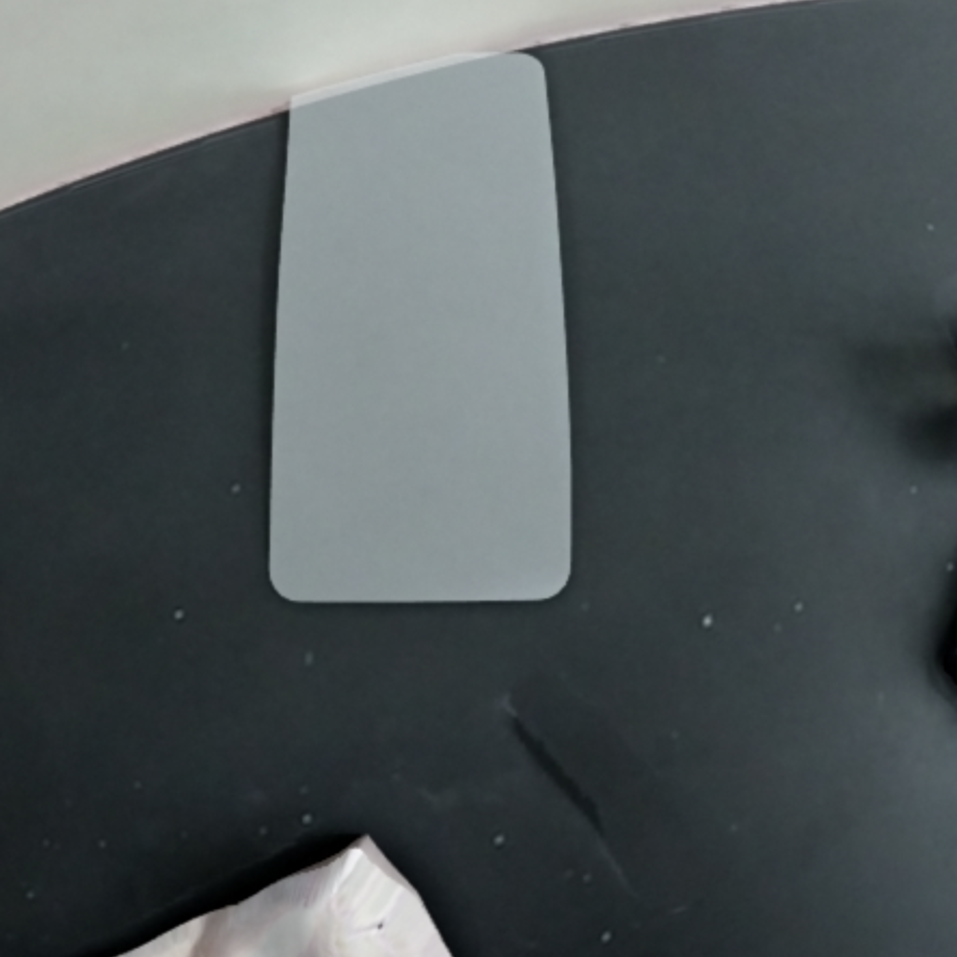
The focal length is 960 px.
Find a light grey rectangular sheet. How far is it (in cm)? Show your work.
Pixel: (376, 510)
Edge pixels: (277, 327), (563, 327)
Size in pixels = 563 − 277 = 286 px
Real size ≈ 7.3 cm
Depth = focal length × real size / size in pixels = 960 × 7.3 / 286 = 24.5 cm
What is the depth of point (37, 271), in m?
0.257
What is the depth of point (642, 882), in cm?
20.6
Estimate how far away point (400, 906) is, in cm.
19.9
